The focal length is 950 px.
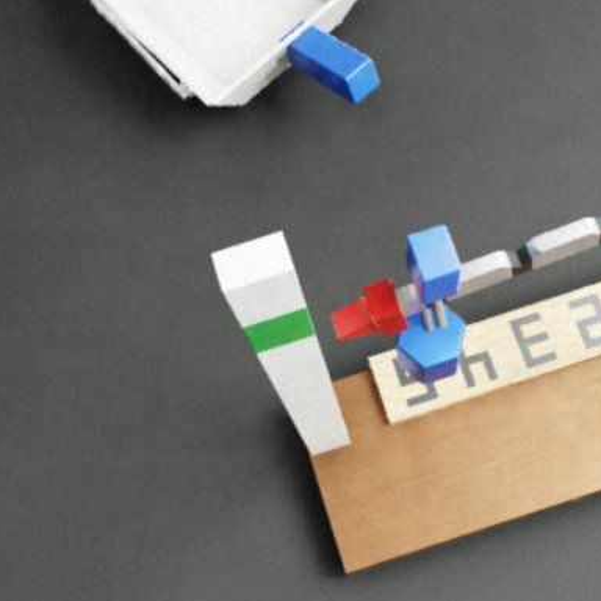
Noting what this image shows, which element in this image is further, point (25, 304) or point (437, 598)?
point (25, 304)

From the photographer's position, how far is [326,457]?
391mm

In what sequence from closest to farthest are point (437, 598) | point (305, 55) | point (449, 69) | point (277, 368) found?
1. point (277, 368)
2. point (437, 598)
3. point (305, 55)
4. point (449, 69)

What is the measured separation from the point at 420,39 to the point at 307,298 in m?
0.144

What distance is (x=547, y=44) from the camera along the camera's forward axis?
1.524 feet

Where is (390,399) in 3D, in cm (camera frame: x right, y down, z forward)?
(3.7, 4.1, 39.2)

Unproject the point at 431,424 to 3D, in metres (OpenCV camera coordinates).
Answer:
(0.054, 0.052, 0.391)

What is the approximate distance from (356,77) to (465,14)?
3.74 inches

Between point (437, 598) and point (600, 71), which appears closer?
point (437, 598)

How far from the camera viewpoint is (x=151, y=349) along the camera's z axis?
1.422 ft

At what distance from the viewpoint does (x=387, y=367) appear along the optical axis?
39.7 centimetres

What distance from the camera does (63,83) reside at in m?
0.488

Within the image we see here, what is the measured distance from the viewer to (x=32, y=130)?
48.1 cm

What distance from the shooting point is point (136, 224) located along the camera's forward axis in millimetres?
456

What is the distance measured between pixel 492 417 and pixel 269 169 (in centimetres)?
16.0

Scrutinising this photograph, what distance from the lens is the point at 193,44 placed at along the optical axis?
1.585ft

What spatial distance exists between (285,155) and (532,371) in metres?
0.159
